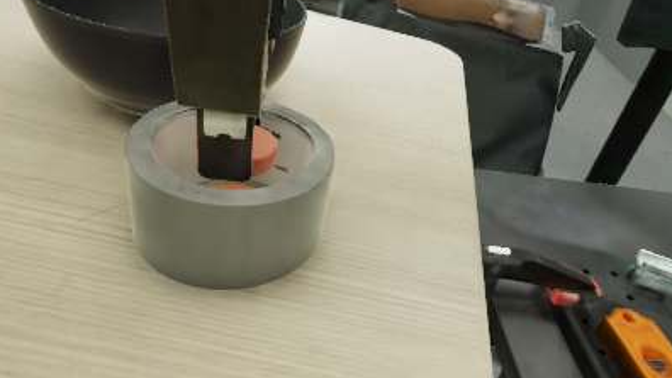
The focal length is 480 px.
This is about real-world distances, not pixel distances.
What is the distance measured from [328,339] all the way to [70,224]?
0.134m

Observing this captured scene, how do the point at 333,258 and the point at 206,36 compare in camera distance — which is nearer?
the point at 206,36

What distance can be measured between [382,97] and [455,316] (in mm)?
239

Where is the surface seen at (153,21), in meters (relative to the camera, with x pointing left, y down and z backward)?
(0.143, -0.134, -0.408)

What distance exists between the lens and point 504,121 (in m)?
0.753

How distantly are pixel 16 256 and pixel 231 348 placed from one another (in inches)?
4.03

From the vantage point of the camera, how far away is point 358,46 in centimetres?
51.3

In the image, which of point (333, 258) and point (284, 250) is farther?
point (333, 258)

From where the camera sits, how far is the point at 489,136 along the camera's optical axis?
29.35 inches

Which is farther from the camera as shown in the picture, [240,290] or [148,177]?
[240,290]

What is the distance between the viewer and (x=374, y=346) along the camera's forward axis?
0.205 metres

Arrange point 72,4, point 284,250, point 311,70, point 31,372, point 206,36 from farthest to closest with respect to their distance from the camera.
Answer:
point 311,70, point 72,4, point 284,250, point 31,372, point 206,36

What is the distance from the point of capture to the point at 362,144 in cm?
34.5

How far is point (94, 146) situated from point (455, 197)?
0.218 m

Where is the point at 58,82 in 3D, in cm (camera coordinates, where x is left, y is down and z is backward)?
(18.3, -7.2, -34.9)

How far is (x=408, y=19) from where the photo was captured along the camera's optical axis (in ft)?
2.649

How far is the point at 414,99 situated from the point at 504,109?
15.49 inches

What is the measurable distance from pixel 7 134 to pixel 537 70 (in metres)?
0.735

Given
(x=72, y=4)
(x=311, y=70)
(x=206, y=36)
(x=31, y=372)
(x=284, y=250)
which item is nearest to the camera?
(x=206, y=36)

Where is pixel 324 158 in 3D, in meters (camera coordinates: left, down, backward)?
(0.004, -0.014, -0.231)

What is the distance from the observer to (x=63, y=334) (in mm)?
193

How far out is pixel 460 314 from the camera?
0.742ft

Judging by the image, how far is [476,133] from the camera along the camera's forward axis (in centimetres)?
74.6
